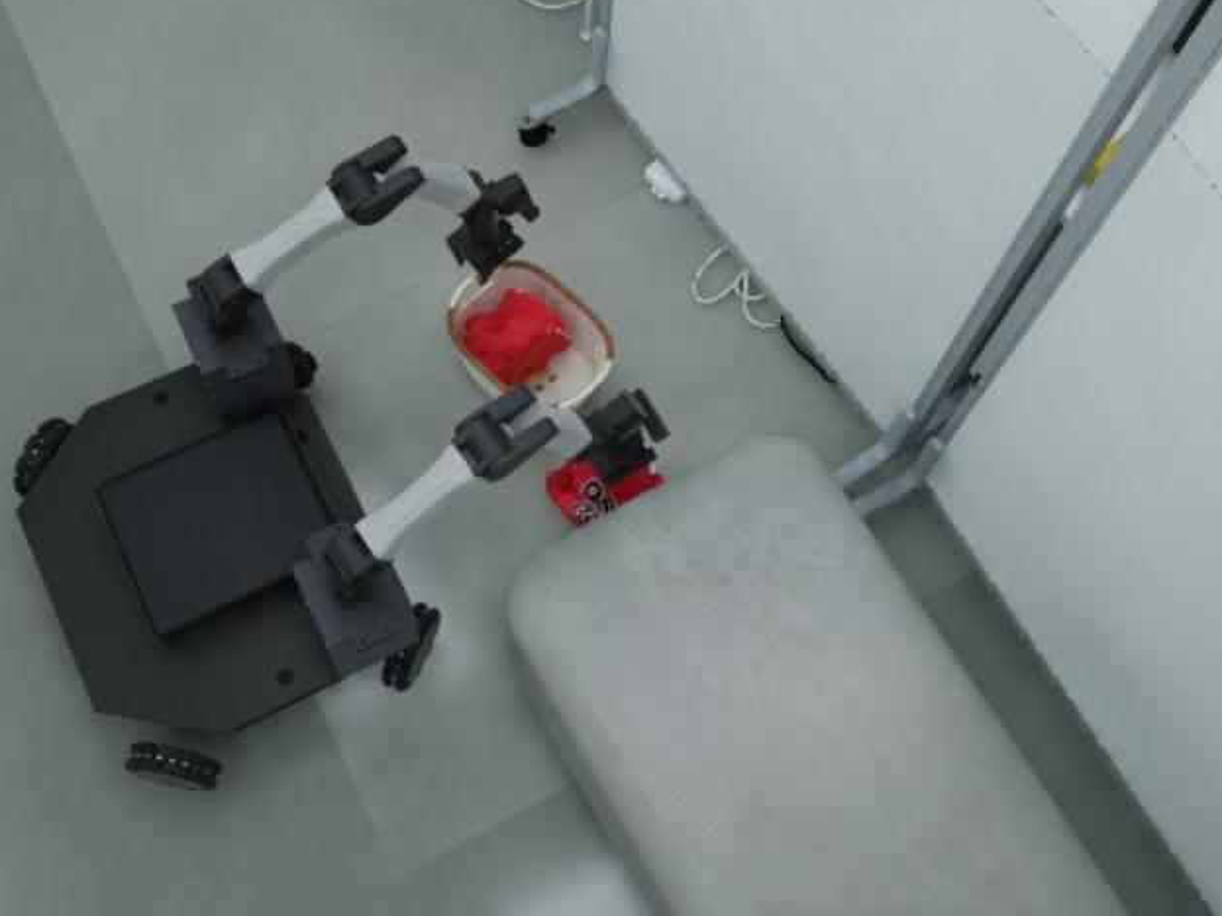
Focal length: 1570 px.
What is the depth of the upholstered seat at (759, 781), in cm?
239.9
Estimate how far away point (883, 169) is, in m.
2.42
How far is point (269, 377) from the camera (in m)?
2.66
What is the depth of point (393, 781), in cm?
266.3
